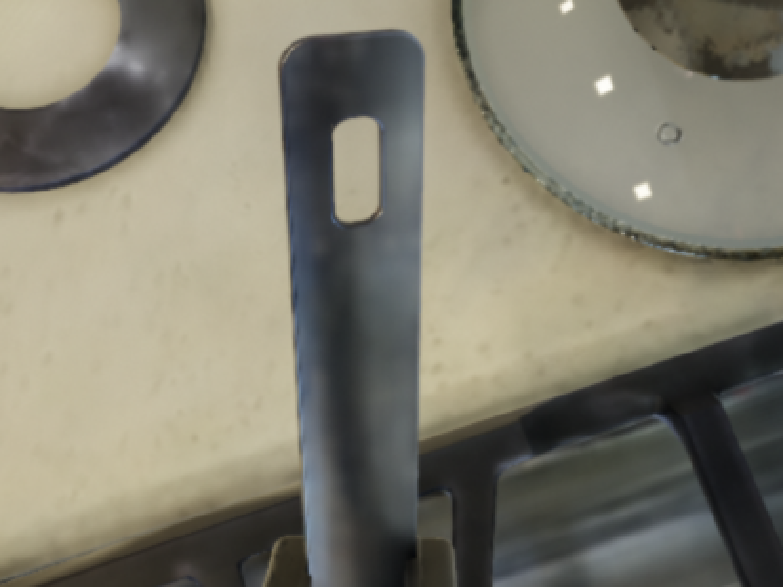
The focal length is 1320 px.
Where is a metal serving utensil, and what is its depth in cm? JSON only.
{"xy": [361, 528], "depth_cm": 18.5}
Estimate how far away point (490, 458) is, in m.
0.34
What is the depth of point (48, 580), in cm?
32.8
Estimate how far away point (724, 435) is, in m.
0.34
